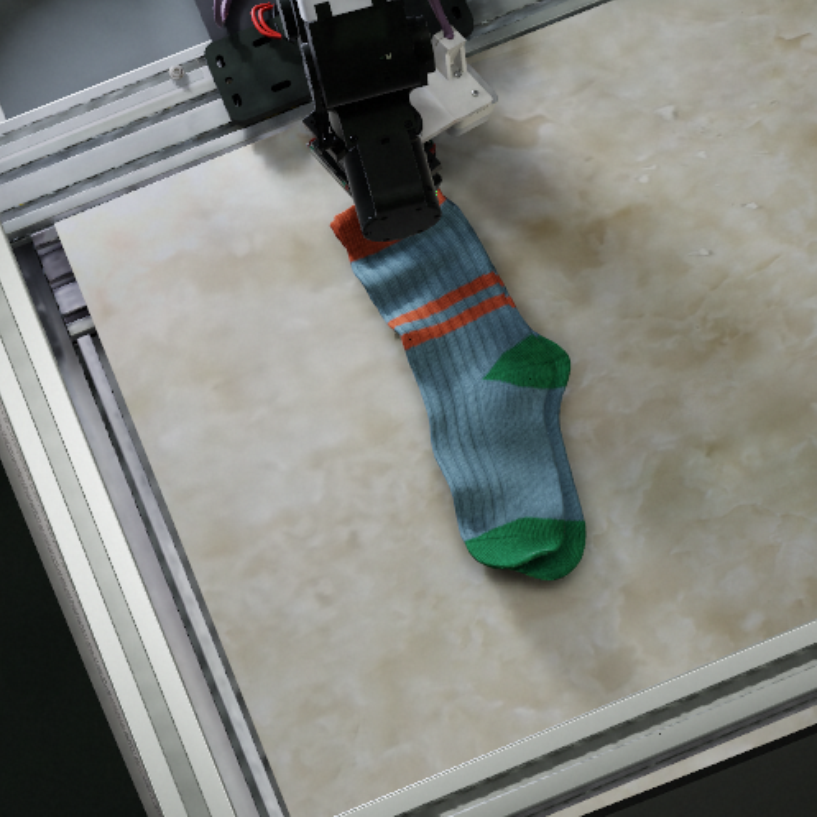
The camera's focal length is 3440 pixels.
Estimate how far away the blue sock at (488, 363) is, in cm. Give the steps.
Real size ≈ 9.5 cm
Endpoints: (421, 391), (540, 343)
Apparent size = √((540 - 421)² + (391 - 343)²) = 128 px
Distance = focal length · real size / apparent size = 3440 · 9.5 / 128 = 255.3 cm
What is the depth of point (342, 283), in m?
2.57
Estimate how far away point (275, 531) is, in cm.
250.3
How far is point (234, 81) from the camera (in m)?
2.61
